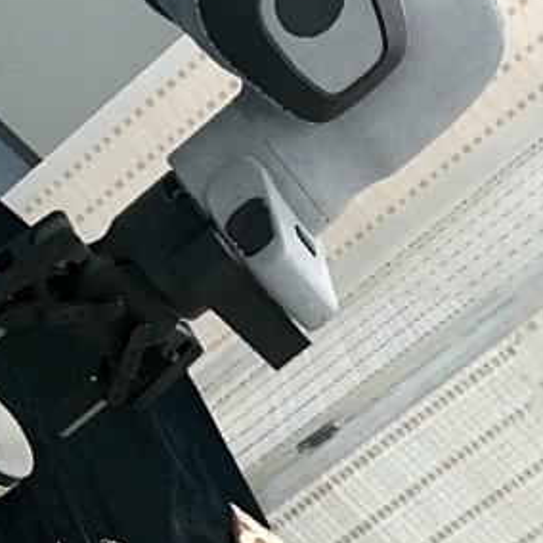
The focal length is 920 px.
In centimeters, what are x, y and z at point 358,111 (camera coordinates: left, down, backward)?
(-4.2, -7.8, -47.2)

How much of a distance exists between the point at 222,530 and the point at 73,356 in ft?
0.726

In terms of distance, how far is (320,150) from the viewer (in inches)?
18.81

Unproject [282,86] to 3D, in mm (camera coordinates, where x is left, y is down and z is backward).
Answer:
(-4, -86, -443)

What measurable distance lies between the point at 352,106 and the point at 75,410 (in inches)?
9.72

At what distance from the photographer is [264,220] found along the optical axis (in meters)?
0.453

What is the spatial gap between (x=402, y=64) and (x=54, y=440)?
1.209ft

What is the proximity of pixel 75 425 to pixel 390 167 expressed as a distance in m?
0.242

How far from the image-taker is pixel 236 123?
485 millimetres

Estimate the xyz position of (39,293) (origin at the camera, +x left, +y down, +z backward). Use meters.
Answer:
(0.127, 0.012, -0.494)

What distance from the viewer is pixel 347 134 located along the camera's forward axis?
477 mm

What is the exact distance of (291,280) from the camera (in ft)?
1.471

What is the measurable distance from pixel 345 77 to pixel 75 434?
387 millimetres

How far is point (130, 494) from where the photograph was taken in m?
0.719

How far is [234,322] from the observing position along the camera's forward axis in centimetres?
46.2

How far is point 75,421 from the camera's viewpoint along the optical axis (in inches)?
21.71

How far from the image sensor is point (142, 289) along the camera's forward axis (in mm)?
512
